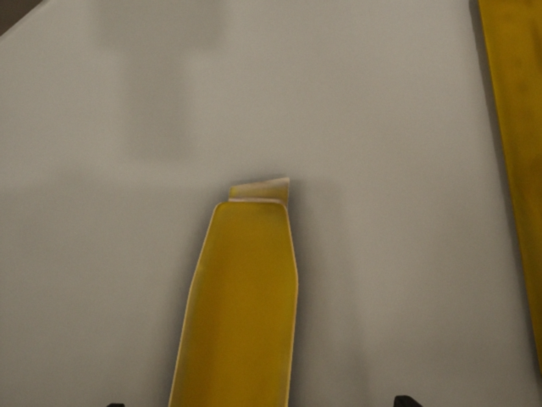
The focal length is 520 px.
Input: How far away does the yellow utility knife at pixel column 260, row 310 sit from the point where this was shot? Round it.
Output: approximately 15 centimetres
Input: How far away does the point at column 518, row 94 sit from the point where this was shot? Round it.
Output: approximately 19 centimetres
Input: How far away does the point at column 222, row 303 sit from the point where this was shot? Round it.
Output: approximately 15 centimetres
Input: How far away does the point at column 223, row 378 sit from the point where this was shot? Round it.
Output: approximately 14 centimetres
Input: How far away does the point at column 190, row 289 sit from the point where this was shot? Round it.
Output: approximately 16 centimetres
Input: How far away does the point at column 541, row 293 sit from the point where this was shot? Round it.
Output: approximately 16 centimetres
